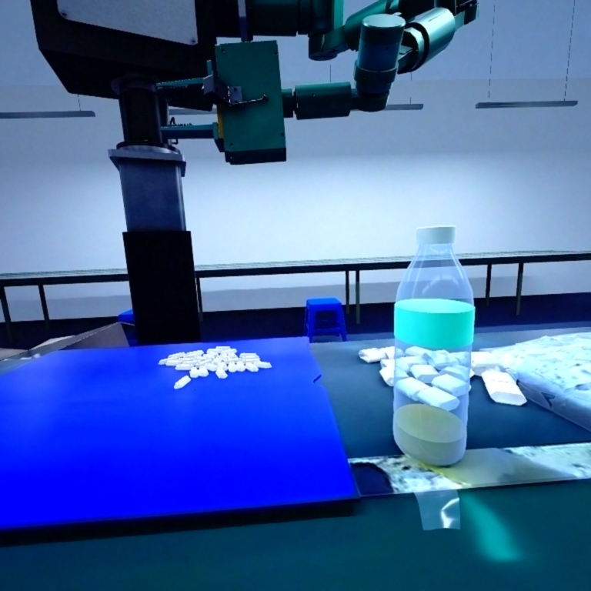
[INFO] camera proximity the clear bottle @ (420, 415) vs the white housing @ (502, 395): clear bottle
[INFO] pixel (265, 439) camera distance (inches): 11.1
[INFO] pixel (173, 214) z distance from camera (inches): 25.8
[INFO] viewer distance to pixel (273, 81) (inches): 16.0
[INFO] the white housing @ (502, 395) to pixel (262, 455) dist (inches): 12.0
[INFO] depth at pixel (139, 166) (inches): 24.4
